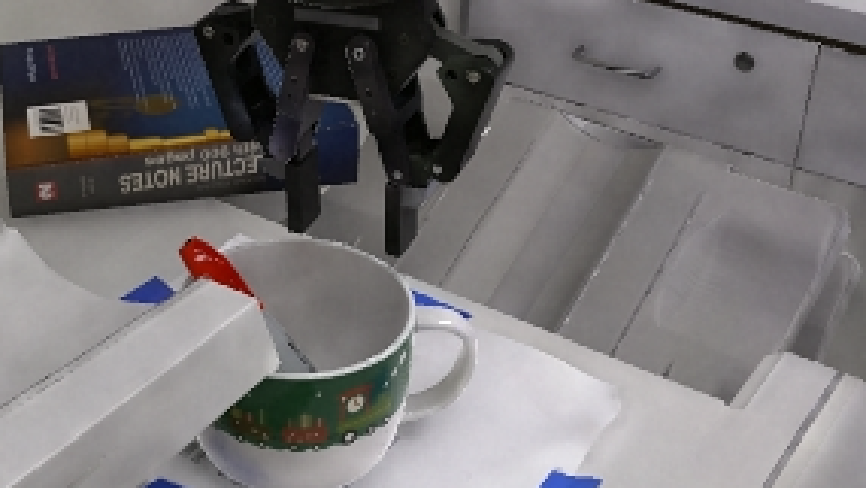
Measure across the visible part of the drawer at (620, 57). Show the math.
True size ≈ 44.1 cm
Edges: (469, 19), (808, 104)
Size in the image = √((808 − 469)² + (104 − 19)²) = 349 px
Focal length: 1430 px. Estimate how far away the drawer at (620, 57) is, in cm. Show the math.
Distance = focal length × true size / size in the image = 1430 × 44.1 / 349 = 180.7 cm
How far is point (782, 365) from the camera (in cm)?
82.1
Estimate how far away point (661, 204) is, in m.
0.997
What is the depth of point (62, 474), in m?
0.458
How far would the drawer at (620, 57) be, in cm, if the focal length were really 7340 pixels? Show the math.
Distance = focal length × true size / size in the image = 7340 × 44.1 / 349 = 927.5 cm
